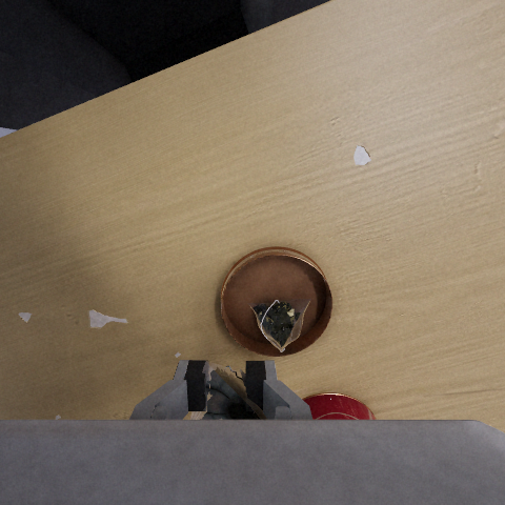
1. How far do I shift left or right to line up with the tea bag @ (289,321)?
a) right 4.4cm
b) left 4.4cm
a)
2. find the forward offset of the tea bag @ (289,321) from the fingertips along the gripper's pointing direction
a) 7.6cm
b) 4.6cm
a)
